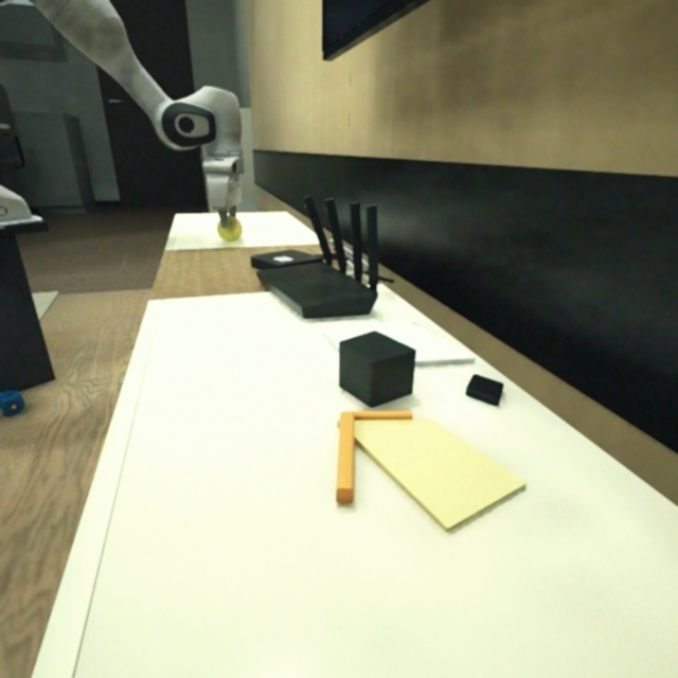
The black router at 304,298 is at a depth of 24.5 in.
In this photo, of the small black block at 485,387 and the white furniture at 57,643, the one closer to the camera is the white furniture.
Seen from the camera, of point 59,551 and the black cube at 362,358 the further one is point 59,551.
